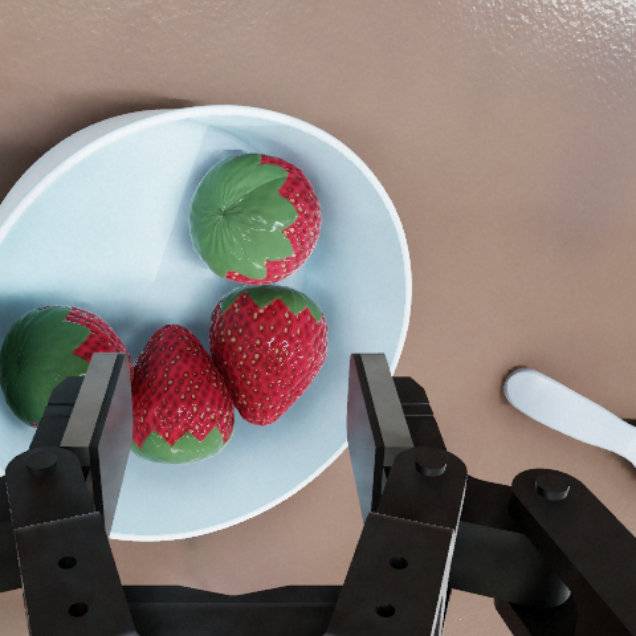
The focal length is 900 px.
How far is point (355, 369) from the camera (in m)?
0.180
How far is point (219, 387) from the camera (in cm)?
25.1
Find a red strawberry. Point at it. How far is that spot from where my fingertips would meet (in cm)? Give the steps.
Where the fingertips would meet: pixel (239, 401), depth ≈ 18.9 cm
Red strawberry: pixel (259, 338), depth ≈ 24.5 cm
Forward = object depth − fingertip depth = 24.5 − 18.9 = 5.6 cm
Right of the fingertips ≈ 0.5 cm
Down from the fingertips ≈ -1.2 cm
Total distance = √(forward² + right² + down²) = √(5.6² + 0.5² + (-1.2)²) = 5.7 cm
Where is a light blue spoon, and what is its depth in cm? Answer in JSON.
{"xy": [586, 424], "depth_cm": 34.3}
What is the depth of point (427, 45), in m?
0.269
